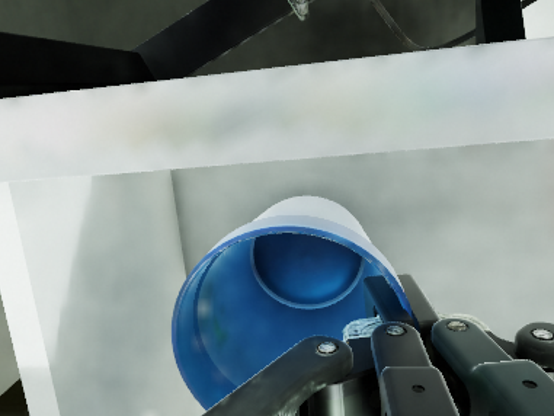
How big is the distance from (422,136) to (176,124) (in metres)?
0.043

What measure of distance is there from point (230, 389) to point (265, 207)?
9.8 centimetres

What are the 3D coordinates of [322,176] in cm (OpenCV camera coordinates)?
(2.2, -1.5, 23.3)

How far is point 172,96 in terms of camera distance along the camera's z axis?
8.4cm

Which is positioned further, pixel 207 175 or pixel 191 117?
pixel 207 175

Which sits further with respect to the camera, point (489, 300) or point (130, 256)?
point (489, 300)

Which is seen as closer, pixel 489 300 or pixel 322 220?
pixel 322 220

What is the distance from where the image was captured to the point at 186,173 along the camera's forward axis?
24.1cm

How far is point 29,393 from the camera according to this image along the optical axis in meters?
0.142

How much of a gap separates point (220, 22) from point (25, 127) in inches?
26.02

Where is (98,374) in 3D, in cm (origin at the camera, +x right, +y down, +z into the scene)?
(-6.2, 5.8, 16.4)

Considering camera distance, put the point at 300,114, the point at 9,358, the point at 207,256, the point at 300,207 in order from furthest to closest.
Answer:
the point at 9,358 → the point at 300,207 → the point at 207,256 → the point at 300,114

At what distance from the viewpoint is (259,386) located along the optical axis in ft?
0.336

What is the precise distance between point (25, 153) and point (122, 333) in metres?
0.110

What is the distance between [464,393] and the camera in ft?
0.390

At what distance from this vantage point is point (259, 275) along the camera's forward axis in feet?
0.745

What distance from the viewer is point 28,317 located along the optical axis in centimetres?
13.5

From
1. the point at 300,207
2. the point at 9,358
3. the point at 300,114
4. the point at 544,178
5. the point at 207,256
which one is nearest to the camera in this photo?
the point at 300,114

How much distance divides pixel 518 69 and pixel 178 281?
19.9 centimetres

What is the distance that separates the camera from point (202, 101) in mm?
84

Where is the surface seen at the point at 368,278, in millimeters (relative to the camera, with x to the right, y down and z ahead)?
(31, 24, 161)

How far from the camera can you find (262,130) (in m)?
0.083

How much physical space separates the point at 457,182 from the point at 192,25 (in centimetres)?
58.3
